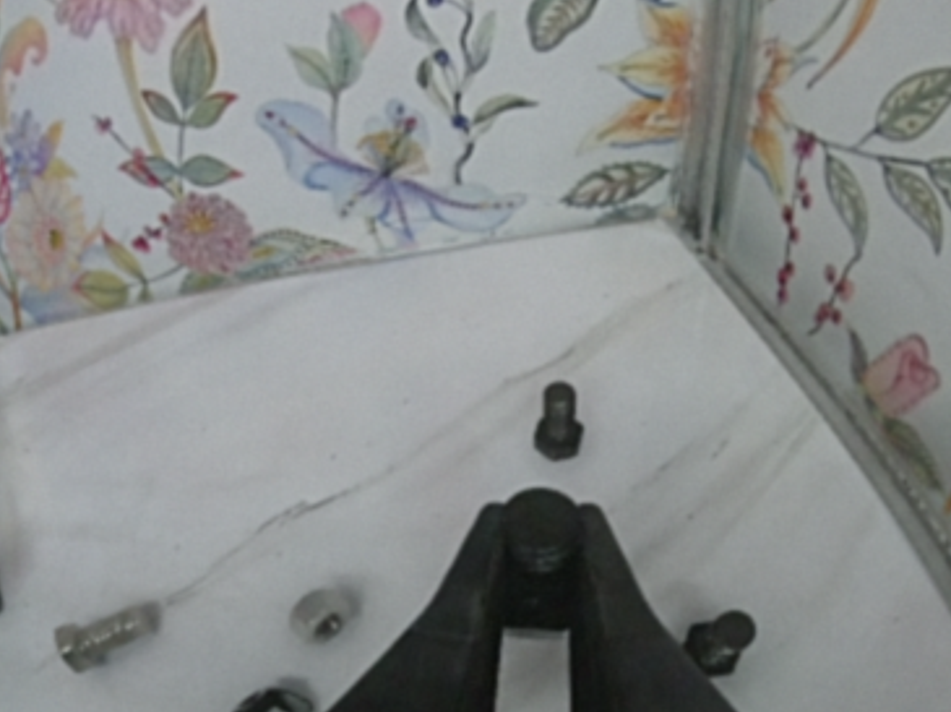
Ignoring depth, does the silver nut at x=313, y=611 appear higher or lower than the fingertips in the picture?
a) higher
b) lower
b
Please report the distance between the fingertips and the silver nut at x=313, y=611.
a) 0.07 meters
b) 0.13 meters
b
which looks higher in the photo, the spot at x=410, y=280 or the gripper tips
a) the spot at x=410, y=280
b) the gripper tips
a
